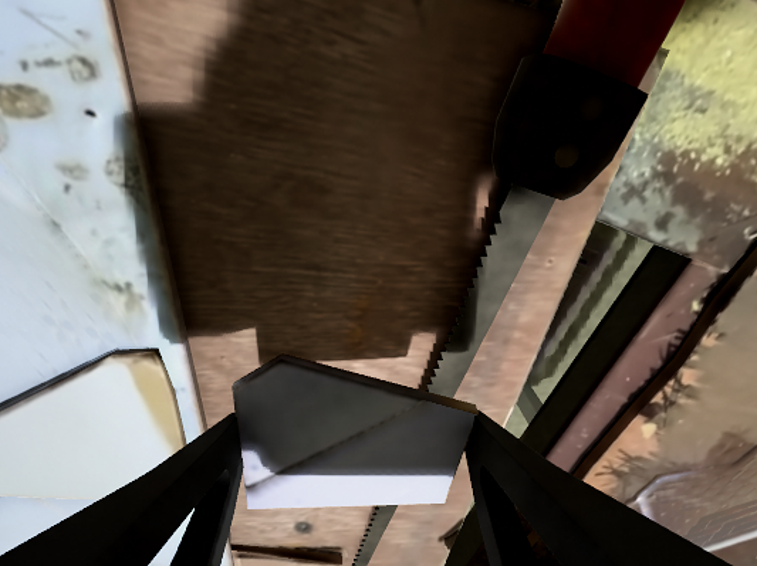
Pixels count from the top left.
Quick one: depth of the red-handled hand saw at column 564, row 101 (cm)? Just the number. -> 10.3
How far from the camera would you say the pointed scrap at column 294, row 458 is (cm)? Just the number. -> 10.7
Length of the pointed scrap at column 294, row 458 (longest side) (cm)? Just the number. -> 6.3
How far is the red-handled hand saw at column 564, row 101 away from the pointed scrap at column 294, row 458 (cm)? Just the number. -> 12.2
